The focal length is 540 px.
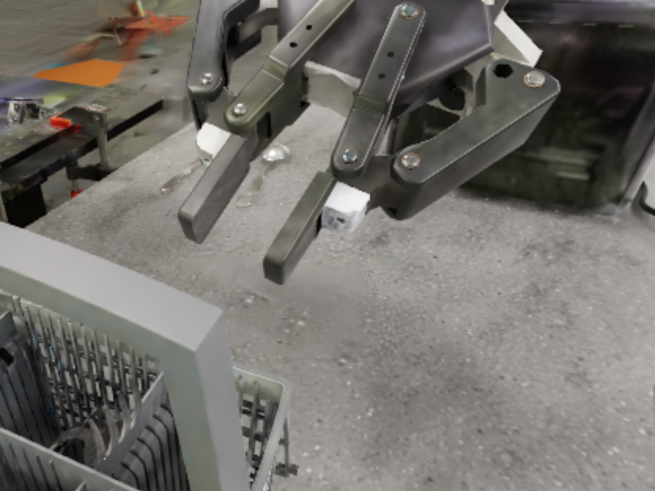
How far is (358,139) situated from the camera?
195 mm

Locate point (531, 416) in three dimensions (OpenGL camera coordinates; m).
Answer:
(0.122, -0.115, -0.395)

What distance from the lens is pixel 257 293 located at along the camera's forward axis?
47.1 cm

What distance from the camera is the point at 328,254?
0.537m

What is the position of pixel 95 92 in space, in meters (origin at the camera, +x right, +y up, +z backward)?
(-0.415, 0.272, -0.901)

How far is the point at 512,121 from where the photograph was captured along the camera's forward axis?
0.200 meters

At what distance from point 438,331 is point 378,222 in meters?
0.170

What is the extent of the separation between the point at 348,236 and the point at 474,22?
35.7 cm

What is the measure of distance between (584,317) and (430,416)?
0.586 feet

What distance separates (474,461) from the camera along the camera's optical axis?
35.5 cm

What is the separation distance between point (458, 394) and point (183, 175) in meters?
0.410

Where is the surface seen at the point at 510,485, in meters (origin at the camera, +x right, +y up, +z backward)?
(0.098, -0.143, -0.345)

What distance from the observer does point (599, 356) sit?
45.6 cm

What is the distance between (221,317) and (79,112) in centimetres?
70.9

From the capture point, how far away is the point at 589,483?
0.356 meters

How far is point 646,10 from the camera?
0.572 m

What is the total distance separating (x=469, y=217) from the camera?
62.1cm

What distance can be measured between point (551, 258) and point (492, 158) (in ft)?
1.236
